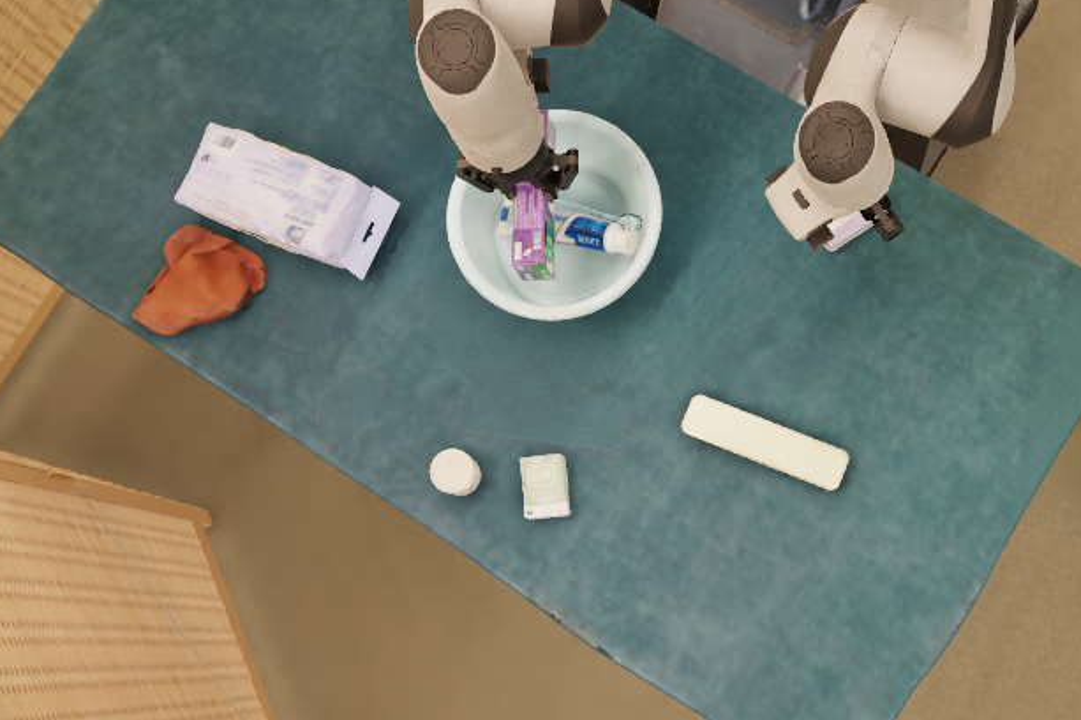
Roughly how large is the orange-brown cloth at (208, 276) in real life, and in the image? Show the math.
True size: about 12.8 cm
Opposite edges: (183, 329), (227, 238)
Size in pixels = sqrt((227 - 183)^2 + (329 - 238)^2) = 101 px
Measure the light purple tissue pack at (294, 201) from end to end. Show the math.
True size: about 25.1 cm
Opposite edges: (194, 160), (382, 238)
Size in pixels = sqrt((382 - 194)^2 + (238 - 160)^2) = 204 px
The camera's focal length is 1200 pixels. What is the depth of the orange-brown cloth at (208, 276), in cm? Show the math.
Distance = focal length * true size / size in pixels = 1200 * 12.8 / 101 = 152.1 cm
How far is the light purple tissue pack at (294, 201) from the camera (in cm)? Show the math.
Distance = focal length * true size / size in pixels = 1200 * 25.1 / 204 = 147.6 cm
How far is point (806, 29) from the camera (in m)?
1.67
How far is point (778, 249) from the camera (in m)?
1.48
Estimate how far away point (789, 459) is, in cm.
142.1
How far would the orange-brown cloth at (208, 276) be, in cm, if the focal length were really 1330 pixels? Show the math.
Distance = focal length * true size / size in pixels = 1330 * 12.8 / 101 = 168.6 cm
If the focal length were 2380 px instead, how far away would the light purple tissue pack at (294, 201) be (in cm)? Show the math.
Distance = focal length * true size / size in pixels = 2380 * 25.1 / 204 = 292.8 cm
